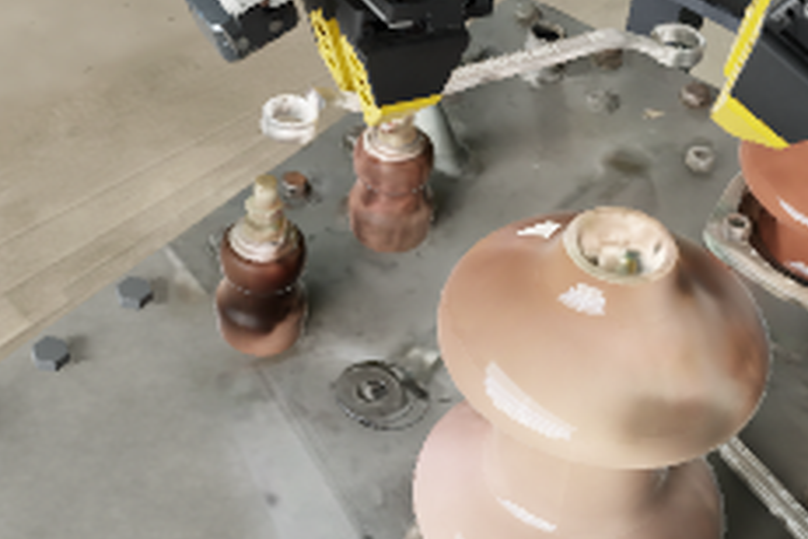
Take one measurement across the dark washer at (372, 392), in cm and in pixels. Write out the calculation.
Actual size ≈ 4.2 cm
Edge pixels: (336, 392), (415, 392)
Size in pixels = 415 − 336 = 79 px
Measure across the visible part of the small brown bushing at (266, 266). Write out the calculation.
Actual size ≈ 4.4 cm
Edge pixels: (220, 266), (303, 266)
Size in pixels = 303 − 220 = 83 px
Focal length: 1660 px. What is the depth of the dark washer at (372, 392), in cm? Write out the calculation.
Depth = focal length × actual size ÷ size in pixels = 1660 × 4.2 ÷ 79 = 88.3 cm
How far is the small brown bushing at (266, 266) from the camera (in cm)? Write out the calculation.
Depth = focal length × actual size ÷ size in pixels = 1660 × 4.4 ÷ 83 = 88.0 cm
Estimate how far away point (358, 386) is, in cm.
88.1
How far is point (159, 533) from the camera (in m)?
0.81
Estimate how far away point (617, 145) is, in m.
1.06
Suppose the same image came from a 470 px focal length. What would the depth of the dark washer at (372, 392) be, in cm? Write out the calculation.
Depth = focal length × actual size ÷ size in pixels = 470 × 4.2 ÷ 79 = 25.0 cm
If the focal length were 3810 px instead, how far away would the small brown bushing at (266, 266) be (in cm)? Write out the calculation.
Depth = focal length × actual size ÷ size in pixels = 3810 × 4.4 ÷ 83 = 202.0 cm
